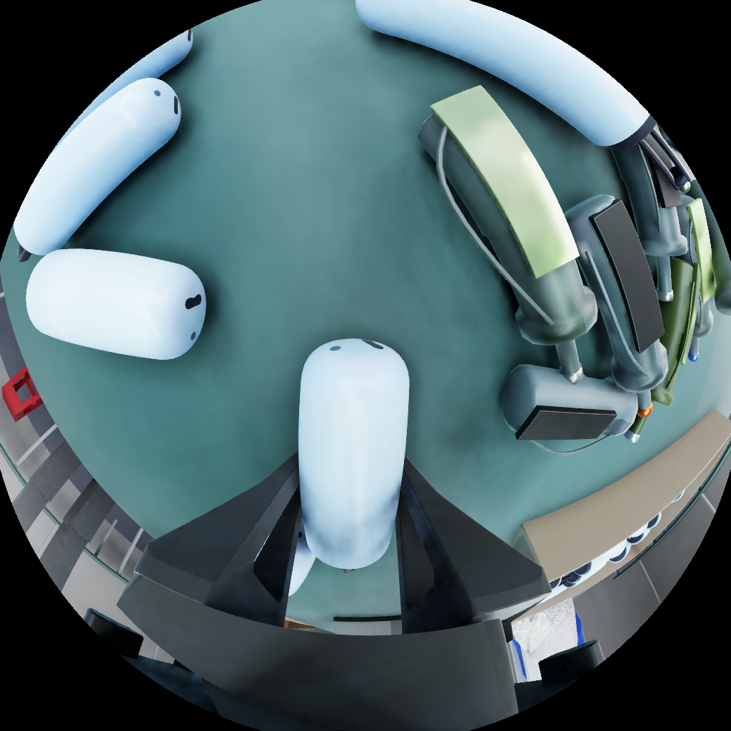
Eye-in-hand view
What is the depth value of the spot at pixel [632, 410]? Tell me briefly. 0.073 m or so.
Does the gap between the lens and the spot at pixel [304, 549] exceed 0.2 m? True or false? false
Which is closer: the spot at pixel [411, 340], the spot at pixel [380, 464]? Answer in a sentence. The spot at pixel [380, 464] is closest.
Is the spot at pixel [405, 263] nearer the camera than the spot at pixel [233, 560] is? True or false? false
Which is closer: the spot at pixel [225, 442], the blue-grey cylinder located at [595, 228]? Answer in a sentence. The blue-grey cylinder located at [595, 228] is the nearer one.
